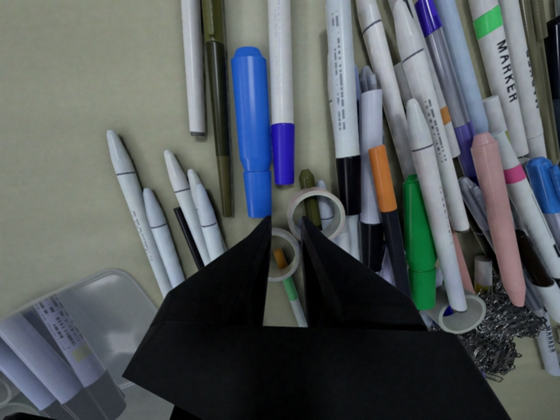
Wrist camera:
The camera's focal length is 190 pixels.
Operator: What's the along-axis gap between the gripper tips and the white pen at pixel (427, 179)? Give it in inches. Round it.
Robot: 1 inch.
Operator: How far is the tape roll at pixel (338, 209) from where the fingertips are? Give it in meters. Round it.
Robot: 0.05 meters.
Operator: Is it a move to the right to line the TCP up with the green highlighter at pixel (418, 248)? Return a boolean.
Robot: True
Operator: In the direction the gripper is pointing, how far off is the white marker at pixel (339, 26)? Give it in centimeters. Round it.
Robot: 6 centimeters.
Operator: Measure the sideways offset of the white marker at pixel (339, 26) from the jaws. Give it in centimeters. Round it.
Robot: 3 centimeters to the right.
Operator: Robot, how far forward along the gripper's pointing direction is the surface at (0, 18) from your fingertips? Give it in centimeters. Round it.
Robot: 8 centimeters.
